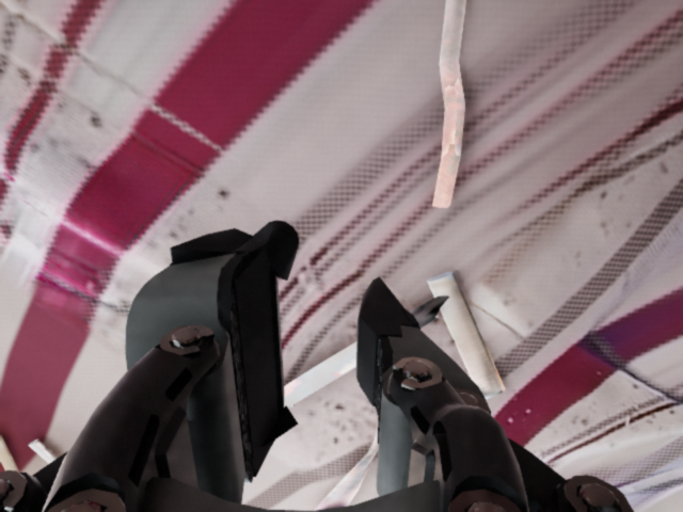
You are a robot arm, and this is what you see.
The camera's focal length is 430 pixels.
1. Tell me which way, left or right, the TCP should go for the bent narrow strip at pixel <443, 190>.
Right, judging by the image.
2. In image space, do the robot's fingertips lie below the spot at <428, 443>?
No.
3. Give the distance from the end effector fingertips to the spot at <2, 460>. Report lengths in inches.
The fingertips are 7.8 inches from the spot at <2, 460>.
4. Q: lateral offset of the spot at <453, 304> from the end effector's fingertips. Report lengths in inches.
Estimate: 1.9 inches right.
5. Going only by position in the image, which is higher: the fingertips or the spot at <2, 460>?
In the image, the fingertips appear higher than the spot at <2, 460>.
